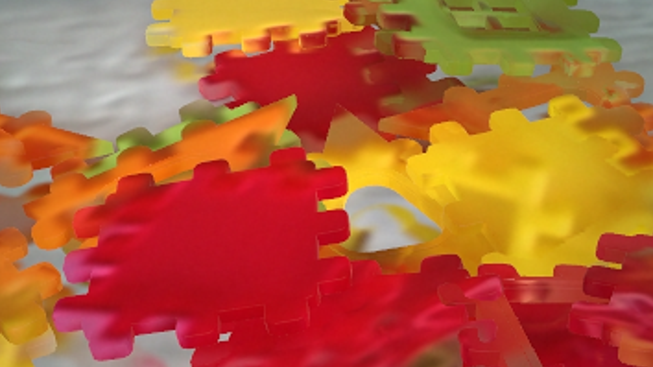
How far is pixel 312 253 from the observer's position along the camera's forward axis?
25.6 centimetres

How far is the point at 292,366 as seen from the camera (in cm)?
23.9

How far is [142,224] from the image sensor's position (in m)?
0.27

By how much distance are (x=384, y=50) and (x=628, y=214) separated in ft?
0.25

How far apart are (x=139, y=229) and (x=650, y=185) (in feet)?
0.33

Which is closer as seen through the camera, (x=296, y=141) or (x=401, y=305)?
(x=401, y=305)

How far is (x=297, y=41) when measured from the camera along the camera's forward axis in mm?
350

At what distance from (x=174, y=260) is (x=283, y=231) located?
2.0 centimetres

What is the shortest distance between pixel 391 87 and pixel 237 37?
4.3cm

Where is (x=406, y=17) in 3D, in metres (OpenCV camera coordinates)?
(0.018, -0.038, 0.334)

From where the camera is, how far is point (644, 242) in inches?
10.49

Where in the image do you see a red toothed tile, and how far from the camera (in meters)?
(255, 255), 0.259 meters

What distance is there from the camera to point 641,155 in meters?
0.30

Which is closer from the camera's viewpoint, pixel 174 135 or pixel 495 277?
pixel 495 277

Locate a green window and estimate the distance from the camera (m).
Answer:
(554, 39), 0.333 m

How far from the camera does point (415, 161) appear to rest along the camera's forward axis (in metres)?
0.29

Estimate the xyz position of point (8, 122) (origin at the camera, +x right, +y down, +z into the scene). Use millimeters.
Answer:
(-71, -14, 324)

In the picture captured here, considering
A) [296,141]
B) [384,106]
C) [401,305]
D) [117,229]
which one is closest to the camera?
[401,305]

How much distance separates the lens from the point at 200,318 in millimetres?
247
